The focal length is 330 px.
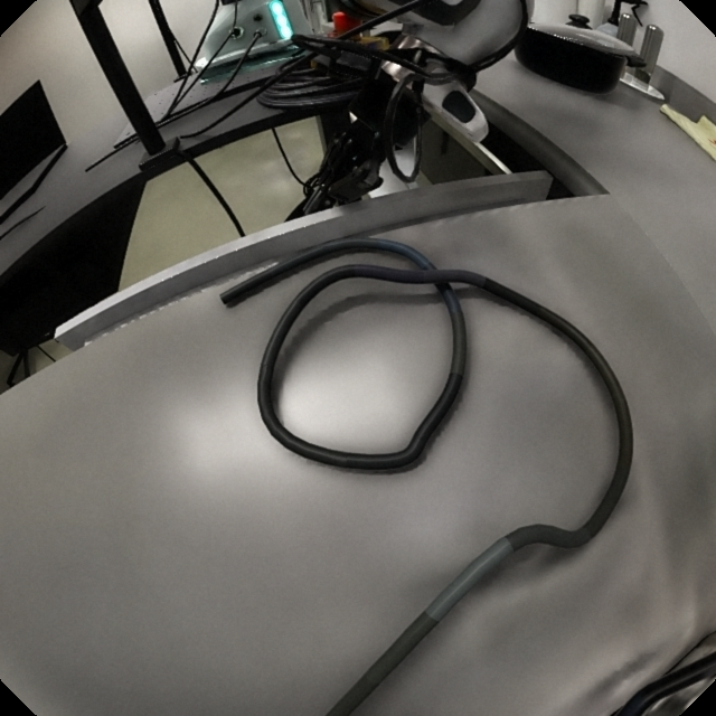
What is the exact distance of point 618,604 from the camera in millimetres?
111

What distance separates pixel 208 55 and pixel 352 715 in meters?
0.798

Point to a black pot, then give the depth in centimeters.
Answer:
(546,47), 34.4 centimeters

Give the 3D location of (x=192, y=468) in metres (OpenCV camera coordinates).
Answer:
(-0.101, 0.067, 0.178)

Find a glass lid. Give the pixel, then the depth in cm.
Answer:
(535, 27), 34.4 cm

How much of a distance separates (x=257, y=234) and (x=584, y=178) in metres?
0.371

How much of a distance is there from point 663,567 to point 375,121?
41.1 cm

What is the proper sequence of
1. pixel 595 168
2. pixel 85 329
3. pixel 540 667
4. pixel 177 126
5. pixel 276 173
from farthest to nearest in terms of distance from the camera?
pixel 276 173 > pixel 177 126 > pixel 85 329 > pixel 595 168 > pixel 540 667

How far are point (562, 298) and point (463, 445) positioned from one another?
5.06 inches

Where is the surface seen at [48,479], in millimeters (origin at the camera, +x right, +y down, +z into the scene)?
(-263, 103, 180)

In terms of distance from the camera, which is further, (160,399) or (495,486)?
(160,399)

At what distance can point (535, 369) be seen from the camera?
0.181 metres

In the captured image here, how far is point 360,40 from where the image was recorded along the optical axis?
0.902 feet

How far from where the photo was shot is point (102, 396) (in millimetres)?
208

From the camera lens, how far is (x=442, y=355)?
192 mm

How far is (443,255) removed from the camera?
22.5 centimetres

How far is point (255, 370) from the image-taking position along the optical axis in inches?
7.94

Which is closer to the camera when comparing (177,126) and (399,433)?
(399,433)

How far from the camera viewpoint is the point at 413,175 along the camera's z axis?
0.700 ft
